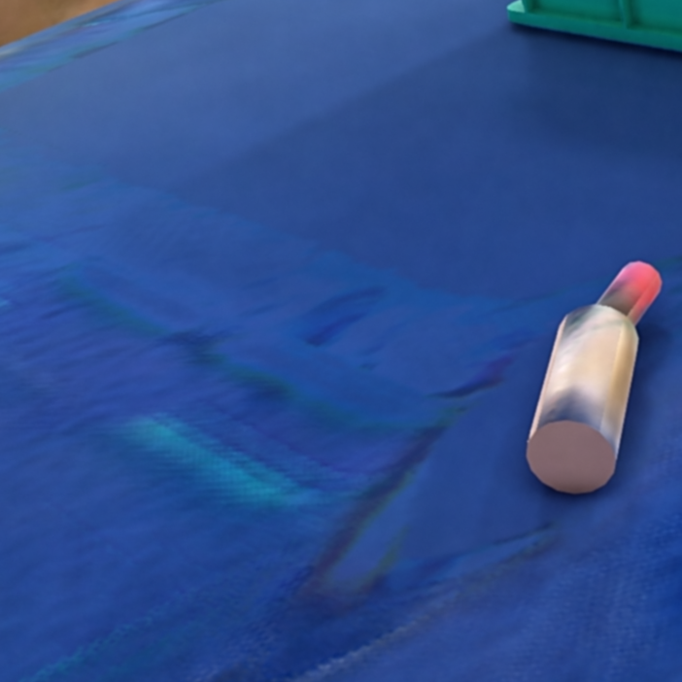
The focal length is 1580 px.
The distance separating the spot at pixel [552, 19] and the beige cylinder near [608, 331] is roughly 43.4 centimetres.
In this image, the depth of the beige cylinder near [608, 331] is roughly 62.4 centimetres.
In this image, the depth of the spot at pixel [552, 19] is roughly 100.7 centimetres.
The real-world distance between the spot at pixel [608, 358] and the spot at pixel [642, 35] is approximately 40.5 centimetres.
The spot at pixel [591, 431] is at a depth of 57.2 centimetres.
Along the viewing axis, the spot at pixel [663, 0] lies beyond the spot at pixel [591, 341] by 32.5 centimetres.
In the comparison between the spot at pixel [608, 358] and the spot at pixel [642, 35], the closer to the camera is the spot at pixel [608, 358].
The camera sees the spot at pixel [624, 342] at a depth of 62.5 centimetres.
